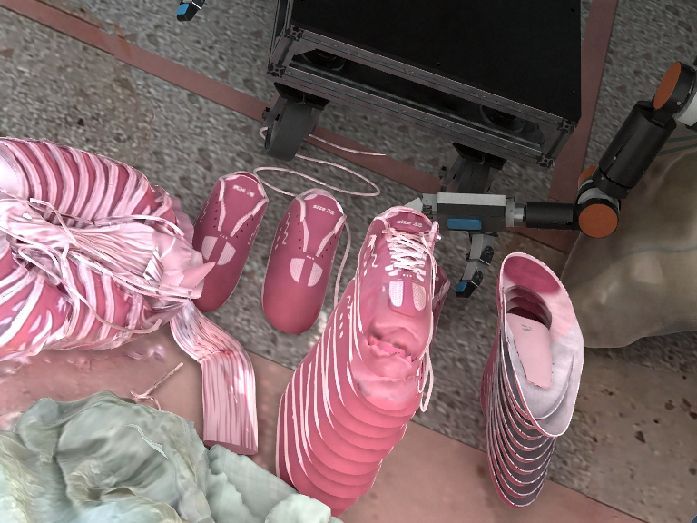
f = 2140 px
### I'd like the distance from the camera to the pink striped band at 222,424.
3.30 m

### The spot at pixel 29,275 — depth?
3.19 m

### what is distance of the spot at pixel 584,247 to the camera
3.78 m

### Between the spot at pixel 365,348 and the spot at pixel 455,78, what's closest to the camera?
the spot at pixel 365,348

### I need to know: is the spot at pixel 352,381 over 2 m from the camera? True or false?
true

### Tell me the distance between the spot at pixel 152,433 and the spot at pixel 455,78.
0.82 m

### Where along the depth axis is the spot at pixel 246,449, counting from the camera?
3.29 m

